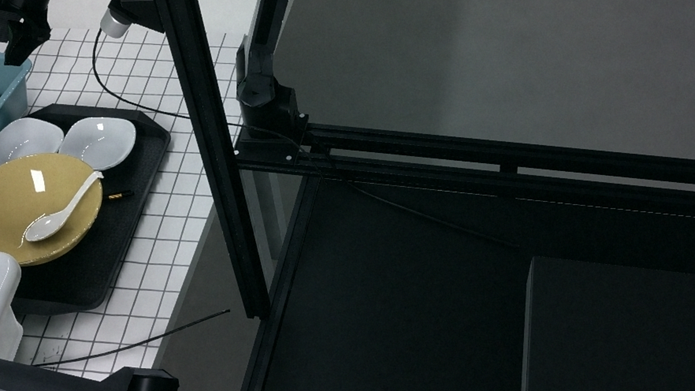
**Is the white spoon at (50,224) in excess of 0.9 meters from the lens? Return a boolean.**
True

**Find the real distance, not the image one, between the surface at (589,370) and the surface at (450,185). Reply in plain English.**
In the real scene, the surface at (589,370) and the surface at (450,185) are separated by 0.42 meters, point to point.

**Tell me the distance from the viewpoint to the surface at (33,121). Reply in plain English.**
In this image, the depth of the surface at (33,121) is roughly 1.42 meters.

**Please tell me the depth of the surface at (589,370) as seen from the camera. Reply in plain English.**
The photo places the surface at (589,370) at a depth of 1.06 meters.

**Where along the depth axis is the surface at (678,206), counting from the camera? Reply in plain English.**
The camera sees the surface at (678,206) at a depth of 1.29 meters.

